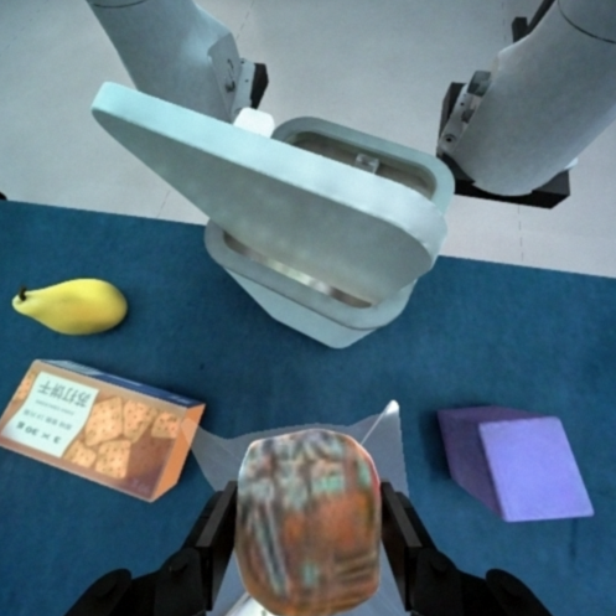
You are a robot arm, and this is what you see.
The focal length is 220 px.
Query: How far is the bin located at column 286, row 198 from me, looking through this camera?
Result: Depth: 5.8cm.
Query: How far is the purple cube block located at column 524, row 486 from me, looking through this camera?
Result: Depth: 17.0cm.
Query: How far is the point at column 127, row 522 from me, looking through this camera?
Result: Depth: 24.0cm.
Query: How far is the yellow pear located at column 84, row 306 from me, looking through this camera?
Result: Depth: 25.4cm.
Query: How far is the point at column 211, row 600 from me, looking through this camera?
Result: Depth: 7.6cm.
